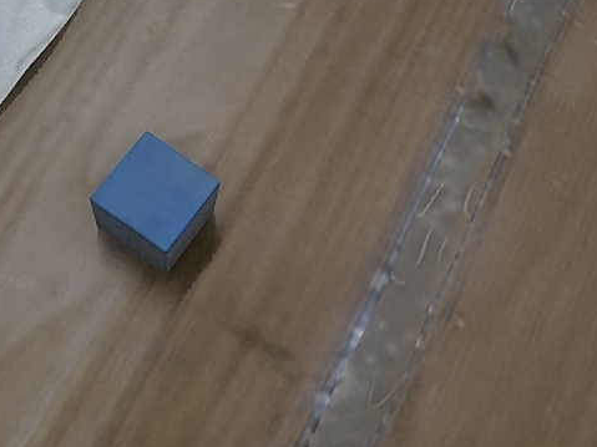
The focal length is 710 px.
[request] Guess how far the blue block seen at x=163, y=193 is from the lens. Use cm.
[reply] 19.1 cm
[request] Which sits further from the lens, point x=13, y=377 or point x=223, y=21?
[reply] point x=223, y=21
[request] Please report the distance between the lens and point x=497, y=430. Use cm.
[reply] 21.5 cm
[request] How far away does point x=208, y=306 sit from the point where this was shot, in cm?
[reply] 20.9 cm
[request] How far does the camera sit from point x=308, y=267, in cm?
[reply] 21.9 cm
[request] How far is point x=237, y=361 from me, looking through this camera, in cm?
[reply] 20.6 cm
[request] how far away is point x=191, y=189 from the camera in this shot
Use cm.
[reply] 19.2 cm
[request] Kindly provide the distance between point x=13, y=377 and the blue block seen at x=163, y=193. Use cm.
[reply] 6.7 cm
